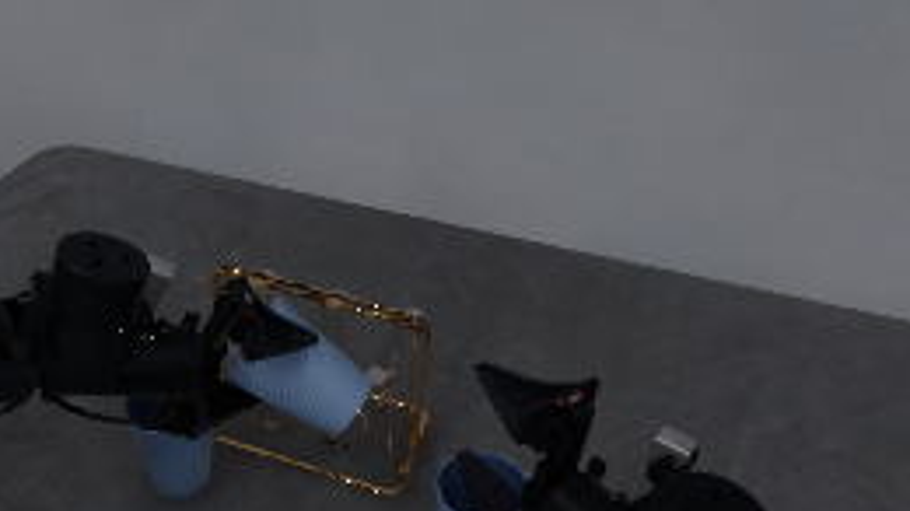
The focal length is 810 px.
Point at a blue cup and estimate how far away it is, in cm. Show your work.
Location: (323, 404)
Endpoints: (280, 409), (326, 339)
Apparent size = sqrt((326 - 280)^2 + (409 - 339)^2) = 84 px
True size: about 6.8 cm
Distance from the camera = focal length * true size / apparent size = 810 * 6.8 / 84 = 65.6 cm
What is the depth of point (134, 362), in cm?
57.7
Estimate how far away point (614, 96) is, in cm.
105.0
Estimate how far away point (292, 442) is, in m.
0.873
